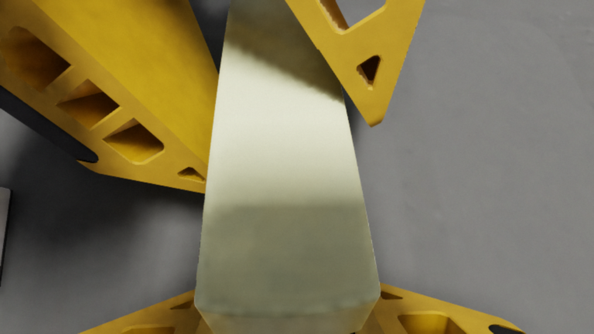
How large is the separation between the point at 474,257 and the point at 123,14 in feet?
0.390

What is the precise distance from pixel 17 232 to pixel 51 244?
0.040ft

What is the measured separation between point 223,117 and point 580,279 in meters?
0.120

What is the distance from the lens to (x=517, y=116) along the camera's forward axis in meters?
0.131

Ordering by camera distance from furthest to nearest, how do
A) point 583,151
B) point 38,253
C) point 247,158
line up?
point 583,151 > point 38,253 > point 247,158

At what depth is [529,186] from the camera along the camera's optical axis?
119 millimetres

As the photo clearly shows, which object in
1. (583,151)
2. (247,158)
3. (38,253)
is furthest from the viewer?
(583,151)

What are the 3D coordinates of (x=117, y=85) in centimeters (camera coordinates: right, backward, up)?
(-3.5, -6.5, 1.6)

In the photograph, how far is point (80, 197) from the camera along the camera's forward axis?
0.364 ft

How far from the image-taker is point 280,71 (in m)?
0.075

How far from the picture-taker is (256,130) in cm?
6.5

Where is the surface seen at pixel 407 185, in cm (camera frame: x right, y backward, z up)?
(3.8, -11.7, -0.7)

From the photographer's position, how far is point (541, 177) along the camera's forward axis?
0.121 metres

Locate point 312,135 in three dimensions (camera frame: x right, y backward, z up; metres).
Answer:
(0.003, -0.064, 0.006)

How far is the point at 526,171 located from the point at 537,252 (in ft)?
0.096

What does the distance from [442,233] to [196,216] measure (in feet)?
0.265

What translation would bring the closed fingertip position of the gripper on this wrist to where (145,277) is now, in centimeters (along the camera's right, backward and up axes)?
(-4.3, -0.9, 0.2)

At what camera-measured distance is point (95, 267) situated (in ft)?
0.334

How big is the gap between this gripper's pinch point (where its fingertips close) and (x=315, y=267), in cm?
4.7

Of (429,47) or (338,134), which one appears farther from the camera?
(429,47)

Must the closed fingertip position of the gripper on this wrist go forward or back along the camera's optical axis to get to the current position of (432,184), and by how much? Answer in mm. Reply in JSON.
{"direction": "forward", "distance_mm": 26}

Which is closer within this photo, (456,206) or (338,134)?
(338,134)

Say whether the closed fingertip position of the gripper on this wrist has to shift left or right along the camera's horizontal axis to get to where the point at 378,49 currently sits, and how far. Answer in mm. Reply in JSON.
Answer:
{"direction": "right", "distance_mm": 17}

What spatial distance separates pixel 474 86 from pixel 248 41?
3.94 inches

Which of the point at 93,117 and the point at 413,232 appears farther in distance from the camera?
the point at 413,232

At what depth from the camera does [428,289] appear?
10.3 cm

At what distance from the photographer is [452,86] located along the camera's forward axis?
13.6 centimetres
